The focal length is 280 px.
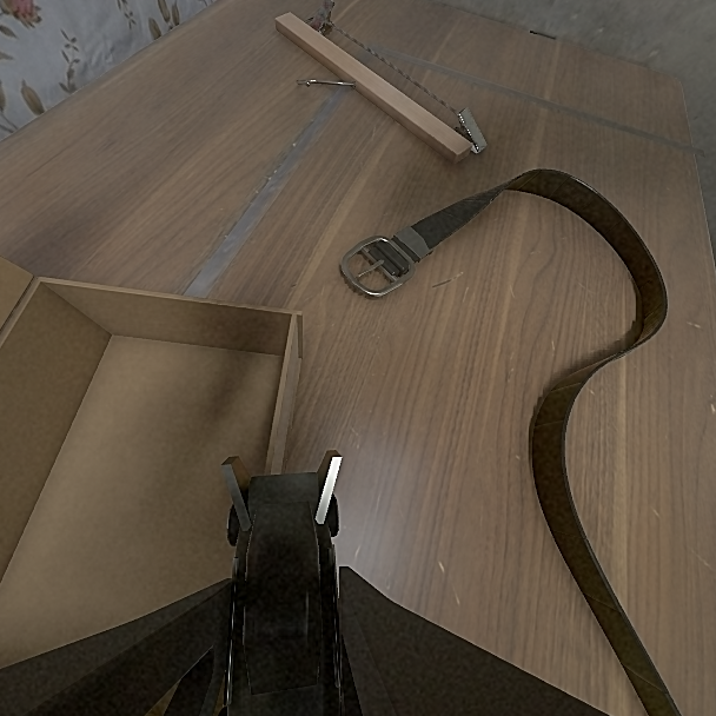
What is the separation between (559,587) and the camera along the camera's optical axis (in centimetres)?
19.1

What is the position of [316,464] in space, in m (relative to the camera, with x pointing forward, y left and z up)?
(0.188, 0.032, -0.073)

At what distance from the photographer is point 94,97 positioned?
29.1cm

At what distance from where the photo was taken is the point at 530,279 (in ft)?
0.967

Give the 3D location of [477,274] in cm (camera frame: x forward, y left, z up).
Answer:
(28.5, -10.8, 7.8)

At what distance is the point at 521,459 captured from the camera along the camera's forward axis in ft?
0.719

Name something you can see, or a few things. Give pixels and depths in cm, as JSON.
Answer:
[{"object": "belt", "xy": [570, 548], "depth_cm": 19.0}, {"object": "wooden hanger", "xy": [317, 47], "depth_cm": 38.3}]

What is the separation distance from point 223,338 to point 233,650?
0.543 feet

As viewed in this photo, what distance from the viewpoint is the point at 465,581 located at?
7.09 inches

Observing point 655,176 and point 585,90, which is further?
point 585,90

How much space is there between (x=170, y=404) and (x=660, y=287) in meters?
0.427

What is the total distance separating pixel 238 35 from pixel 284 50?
7.1 cm

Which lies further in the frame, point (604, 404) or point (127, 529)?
point (604, 404)

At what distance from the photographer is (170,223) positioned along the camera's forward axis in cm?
24.3

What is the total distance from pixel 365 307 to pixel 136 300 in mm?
165

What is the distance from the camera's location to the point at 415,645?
0.032 meters

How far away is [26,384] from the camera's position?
13.2 centimetres

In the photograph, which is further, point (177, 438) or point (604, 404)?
point (604, 404)
